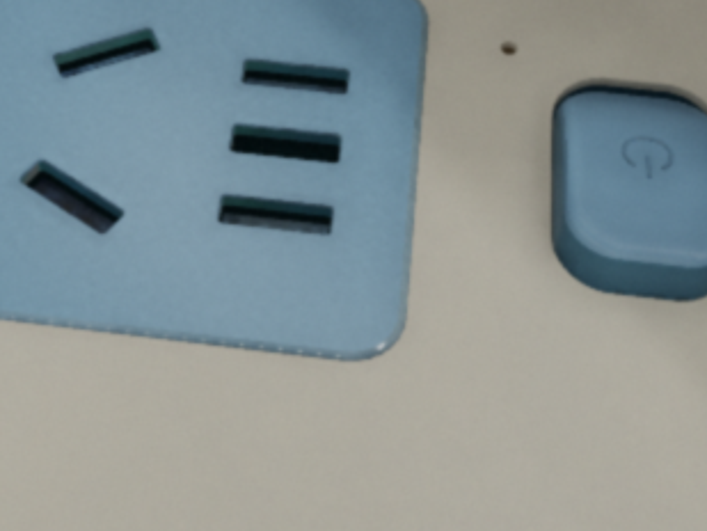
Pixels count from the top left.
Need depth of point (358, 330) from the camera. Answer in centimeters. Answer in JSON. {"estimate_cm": 9.2}
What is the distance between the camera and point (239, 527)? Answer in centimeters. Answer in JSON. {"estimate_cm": 8.4}
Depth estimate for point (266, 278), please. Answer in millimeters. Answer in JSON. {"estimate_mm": 93}
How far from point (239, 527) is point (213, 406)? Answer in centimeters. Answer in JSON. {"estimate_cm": 0.8}
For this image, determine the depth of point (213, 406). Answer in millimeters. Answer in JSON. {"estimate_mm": 88}
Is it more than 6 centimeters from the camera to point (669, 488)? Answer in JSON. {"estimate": true}
